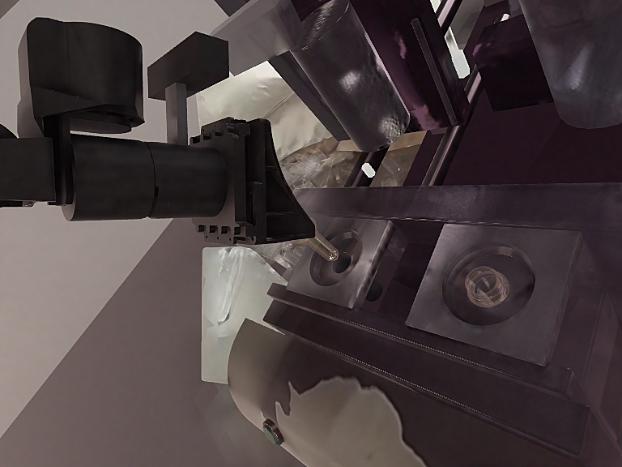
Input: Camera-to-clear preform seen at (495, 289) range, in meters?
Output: Approx. 0.287 m.
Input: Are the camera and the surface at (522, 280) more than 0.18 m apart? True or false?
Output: True.
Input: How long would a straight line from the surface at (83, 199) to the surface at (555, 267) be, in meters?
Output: Approx. 0.310 m.
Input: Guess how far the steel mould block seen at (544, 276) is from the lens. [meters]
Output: Approx. 0.270 m.
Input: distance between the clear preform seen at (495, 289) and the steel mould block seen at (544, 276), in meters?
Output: Approx. 0.033 m.
